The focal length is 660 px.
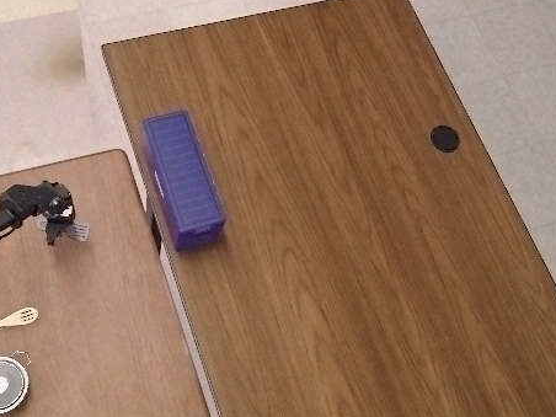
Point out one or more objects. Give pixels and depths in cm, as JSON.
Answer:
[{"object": "wooden slotted spoon", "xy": [14, 320], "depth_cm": 123.7}, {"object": "blue bin", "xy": [172, 156], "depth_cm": 119.6}]

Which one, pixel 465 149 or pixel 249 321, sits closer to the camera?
pixel 249 321

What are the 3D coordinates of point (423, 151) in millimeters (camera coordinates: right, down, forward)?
(317, -123, 1448)

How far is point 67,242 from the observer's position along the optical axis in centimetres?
131.5

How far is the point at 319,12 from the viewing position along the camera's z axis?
153.2 centimetres

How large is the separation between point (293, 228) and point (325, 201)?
93 millimetres

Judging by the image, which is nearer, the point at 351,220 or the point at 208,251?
the point at 208,251

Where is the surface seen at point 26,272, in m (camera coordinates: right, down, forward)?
(-0.494, 0.126, 1.278)

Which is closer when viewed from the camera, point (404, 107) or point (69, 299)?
point (69, 299)

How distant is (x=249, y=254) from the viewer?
1283 mm

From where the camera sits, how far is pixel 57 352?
48.68 inches

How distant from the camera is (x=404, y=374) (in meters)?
1.259

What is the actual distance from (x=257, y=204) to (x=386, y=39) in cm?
53.1

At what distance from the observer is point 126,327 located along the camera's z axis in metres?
1.279

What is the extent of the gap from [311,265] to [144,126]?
1.376ft

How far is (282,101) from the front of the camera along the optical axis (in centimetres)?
142.4

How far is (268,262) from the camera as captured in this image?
1.285m

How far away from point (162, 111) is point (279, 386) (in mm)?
598
